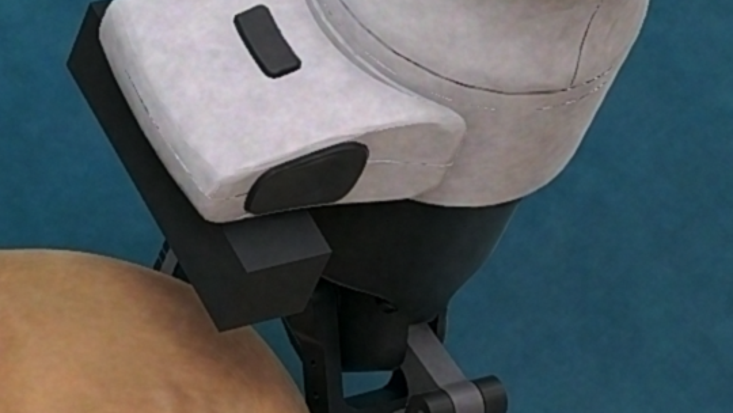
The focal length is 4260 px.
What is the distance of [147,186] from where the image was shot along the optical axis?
108.7cm

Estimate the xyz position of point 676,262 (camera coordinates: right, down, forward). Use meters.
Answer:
(0.097, 0.018, 1.334)

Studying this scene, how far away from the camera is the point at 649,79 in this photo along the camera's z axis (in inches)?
53.89

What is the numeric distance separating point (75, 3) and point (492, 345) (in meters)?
0.183

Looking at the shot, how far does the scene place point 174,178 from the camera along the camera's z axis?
3.464 ft

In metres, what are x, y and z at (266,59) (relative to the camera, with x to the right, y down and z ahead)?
(-0.025, -0.036, 1.055)

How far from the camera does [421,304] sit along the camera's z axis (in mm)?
1129

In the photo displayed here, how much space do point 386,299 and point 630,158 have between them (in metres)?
0.246

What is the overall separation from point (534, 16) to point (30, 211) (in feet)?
1.119

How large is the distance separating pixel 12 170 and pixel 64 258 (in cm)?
20.2

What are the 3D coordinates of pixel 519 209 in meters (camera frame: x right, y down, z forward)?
(0.048, 0.001, 1.343)

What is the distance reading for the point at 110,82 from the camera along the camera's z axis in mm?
1092

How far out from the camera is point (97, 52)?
1.095m

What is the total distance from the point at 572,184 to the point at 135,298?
0.817 feet

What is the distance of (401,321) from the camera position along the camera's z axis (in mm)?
1131

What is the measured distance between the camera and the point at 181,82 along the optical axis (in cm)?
105.2

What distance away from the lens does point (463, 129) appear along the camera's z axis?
1.058 m
